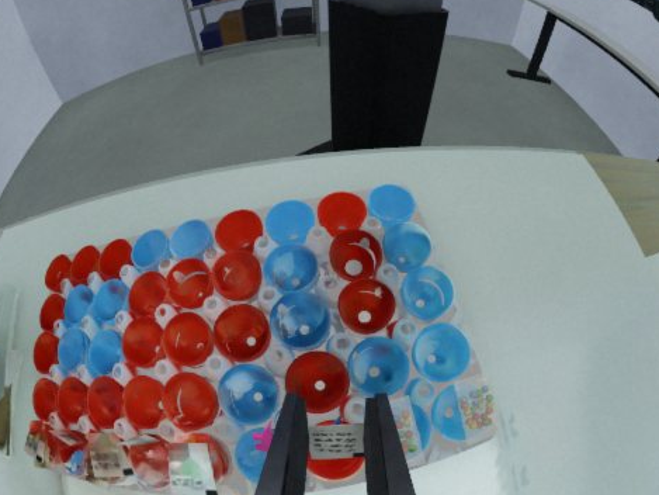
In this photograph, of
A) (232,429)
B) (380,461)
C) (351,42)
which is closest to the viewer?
(380,461)

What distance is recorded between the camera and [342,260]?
0.180 m

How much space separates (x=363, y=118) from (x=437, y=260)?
36.2 centimetres

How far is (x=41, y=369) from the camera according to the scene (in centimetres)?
12.7

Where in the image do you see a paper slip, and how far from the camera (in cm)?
[336, 436], 9.5 cm

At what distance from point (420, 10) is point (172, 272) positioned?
432mm

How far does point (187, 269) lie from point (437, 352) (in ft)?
0.505

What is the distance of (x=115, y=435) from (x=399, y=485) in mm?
147

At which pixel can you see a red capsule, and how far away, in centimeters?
[69, 411], 11.8 centimeters

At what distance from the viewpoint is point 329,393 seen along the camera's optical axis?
14.1cm

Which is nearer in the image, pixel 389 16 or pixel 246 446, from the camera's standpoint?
pixel 246 446

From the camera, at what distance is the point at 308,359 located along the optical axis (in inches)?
5.52

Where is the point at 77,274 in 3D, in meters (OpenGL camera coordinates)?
(-0.190, -0.020, -0.169)

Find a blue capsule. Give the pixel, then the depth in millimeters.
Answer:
(280, 258), 172 millimeters

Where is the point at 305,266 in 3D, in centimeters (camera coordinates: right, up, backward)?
(-1.4, -1.1, -17.6)

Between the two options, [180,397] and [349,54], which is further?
[349,54]

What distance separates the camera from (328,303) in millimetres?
154

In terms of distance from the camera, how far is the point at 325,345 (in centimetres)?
14.6

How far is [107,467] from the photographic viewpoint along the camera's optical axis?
9.3cm

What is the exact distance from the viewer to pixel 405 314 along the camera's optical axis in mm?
163
